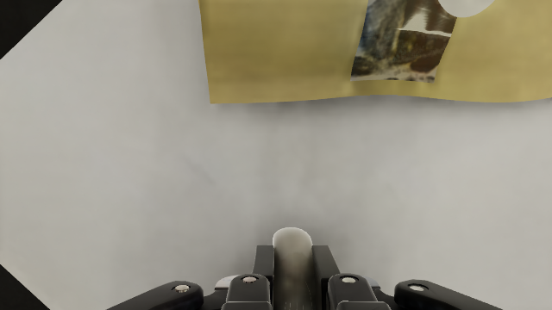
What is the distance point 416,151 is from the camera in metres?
0.197

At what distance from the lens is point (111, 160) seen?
19.9 cm

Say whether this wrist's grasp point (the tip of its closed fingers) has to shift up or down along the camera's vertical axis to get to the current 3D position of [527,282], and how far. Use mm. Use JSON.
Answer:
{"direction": "down", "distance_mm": 25}

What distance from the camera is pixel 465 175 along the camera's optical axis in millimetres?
201

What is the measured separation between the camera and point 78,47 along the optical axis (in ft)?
0.593

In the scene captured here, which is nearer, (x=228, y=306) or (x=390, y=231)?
(x=228, y=306)

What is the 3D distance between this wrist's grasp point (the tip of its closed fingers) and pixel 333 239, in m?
0.058

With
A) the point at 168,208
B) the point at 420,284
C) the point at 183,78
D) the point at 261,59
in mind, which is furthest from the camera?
the point at 168,208

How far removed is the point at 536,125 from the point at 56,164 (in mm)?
242

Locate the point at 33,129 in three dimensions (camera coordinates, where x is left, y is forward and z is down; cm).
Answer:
(12.1, 19.3, -1.3)

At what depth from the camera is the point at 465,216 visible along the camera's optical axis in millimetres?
209

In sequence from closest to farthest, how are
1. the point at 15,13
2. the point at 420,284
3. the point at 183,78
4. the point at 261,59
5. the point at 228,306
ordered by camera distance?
the point at 228,306 < the point at 420,284 < the point at 261,59 < the point at 183,78 < the point at 15,13

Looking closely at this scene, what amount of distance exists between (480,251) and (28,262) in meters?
0.253

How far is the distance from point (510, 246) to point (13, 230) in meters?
0.272

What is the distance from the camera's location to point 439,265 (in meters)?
0.219

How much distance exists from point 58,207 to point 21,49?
0.082m

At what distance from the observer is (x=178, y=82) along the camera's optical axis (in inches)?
7.32

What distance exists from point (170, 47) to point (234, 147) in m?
0.056

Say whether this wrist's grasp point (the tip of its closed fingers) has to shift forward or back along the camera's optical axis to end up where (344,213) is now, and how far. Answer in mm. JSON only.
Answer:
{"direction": "forward", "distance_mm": 48}

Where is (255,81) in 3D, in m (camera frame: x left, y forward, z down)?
(0.008, 0.152, -0.029)

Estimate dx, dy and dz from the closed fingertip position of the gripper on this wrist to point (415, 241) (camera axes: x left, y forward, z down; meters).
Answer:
(-0.070, 0.053, 0.000)

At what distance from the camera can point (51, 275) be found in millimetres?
221

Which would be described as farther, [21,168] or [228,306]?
[21,168]

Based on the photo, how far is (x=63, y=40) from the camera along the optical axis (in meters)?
0.180

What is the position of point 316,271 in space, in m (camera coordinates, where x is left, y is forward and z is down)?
(-0.014, 0.137, 0.041)

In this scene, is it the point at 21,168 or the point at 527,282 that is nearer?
the point at 21,168

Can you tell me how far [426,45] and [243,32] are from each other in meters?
0.072
